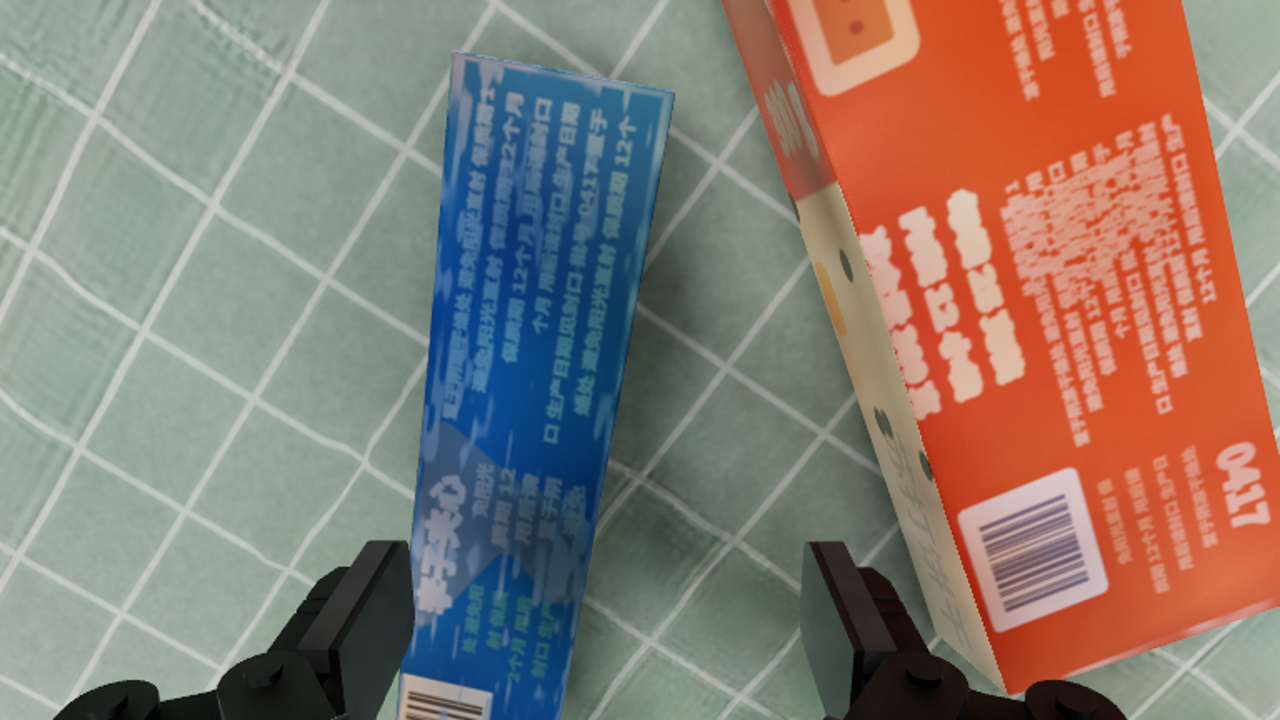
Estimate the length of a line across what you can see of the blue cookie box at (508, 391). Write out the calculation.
Real span ≈ 4.9 cm
Edges: (425, 384), (619, 401)
Apparent span = √((619 − 425)² + (401 − 384)²) = 195 px
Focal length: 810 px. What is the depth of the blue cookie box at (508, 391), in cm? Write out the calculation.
Distance = focal length × real span / apparent span = 810 × 4.9 / 195 = 20.4 cm
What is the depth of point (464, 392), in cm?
20.1
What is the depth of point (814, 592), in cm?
14.9
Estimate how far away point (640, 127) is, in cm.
18.2
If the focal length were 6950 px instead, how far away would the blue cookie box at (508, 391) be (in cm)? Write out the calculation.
Distance = focal length × real span / apparent span = 6950 × 4.9 / 195 = 174.6 cm
